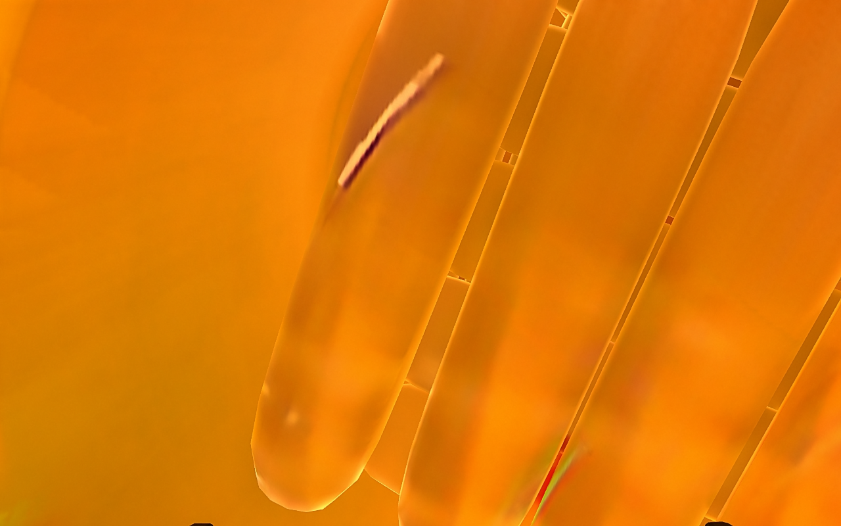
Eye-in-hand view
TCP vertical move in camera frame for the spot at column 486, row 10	up
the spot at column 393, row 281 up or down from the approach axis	down
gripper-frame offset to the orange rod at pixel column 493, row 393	right 1.4 cm / down 5.6 cm / forward 13.4 cm
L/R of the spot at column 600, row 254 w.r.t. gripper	right
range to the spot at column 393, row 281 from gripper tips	15.2 cm
